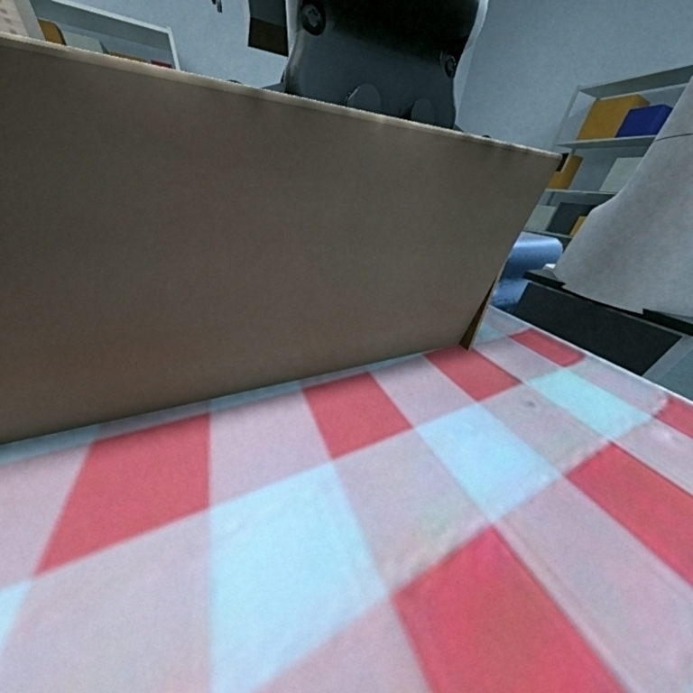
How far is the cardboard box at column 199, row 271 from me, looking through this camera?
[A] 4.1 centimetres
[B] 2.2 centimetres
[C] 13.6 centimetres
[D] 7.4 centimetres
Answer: D
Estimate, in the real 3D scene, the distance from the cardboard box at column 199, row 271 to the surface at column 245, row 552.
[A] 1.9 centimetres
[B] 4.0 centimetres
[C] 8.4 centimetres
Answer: C
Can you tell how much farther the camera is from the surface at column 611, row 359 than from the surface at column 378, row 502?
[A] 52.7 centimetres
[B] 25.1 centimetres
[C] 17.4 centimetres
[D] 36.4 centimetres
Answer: C
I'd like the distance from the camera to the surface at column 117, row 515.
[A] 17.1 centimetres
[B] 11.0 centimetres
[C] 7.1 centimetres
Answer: C
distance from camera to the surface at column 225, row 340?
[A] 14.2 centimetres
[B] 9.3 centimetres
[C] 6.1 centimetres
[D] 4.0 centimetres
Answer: B
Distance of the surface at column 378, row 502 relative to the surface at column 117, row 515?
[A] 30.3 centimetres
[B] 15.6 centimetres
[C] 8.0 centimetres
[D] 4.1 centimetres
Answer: C
